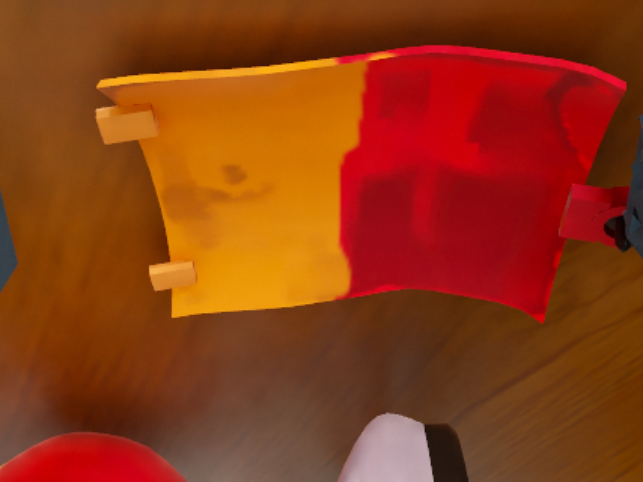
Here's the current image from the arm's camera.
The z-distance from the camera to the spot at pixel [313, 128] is 0.11 m.
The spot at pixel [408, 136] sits 0.11 m from the camera.
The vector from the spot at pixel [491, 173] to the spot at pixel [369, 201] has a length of 0.02 m.
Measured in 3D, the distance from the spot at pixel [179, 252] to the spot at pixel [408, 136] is 0.04 m.
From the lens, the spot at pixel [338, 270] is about 0.13 m away.
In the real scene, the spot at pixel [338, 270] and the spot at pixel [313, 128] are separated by 0.03 m, point to point.
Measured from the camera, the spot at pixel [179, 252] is 0.12 m away.
